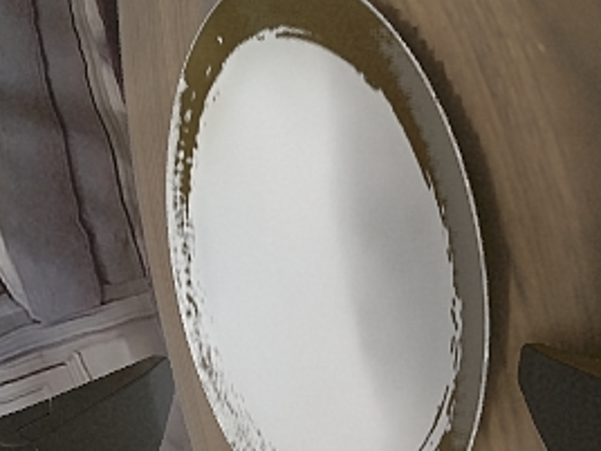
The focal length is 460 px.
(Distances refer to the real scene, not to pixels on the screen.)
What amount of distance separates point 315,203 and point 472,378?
0.092 m

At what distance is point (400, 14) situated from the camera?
0.128m

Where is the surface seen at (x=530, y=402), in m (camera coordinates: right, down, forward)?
(0.053, 0.040, 0.093)

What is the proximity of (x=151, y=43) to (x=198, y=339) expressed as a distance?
10.16 inches

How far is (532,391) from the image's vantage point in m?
0.092

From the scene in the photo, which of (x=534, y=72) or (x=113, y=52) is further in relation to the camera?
(x=113, y=52)

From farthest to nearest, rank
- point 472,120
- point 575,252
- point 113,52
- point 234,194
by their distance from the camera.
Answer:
point 113,52, point 234,194, point 472,120, point 575,252

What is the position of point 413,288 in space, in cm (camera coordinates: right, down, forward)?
(3.4, 1.9, 13.4)

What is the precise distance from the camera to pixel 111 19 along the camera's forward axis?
53.5 cm

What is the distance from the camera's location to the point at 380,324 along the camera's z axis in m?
0.150

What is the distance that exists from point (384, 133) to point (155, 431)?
0.103 meters

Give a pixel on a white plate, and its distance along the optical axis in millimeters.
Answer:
(328, 286), 174 millimeters

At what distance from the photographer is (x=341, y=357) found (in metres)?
0.172

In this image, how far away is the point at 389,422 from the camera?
0.150 meters

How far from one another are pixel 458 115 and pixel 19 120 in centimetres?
46.6

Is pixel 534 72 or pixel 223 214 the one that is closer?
pixel 534 72

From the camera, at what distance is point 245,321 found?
24.9 centimetres

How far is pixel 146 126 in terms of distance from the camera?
1.348 feet
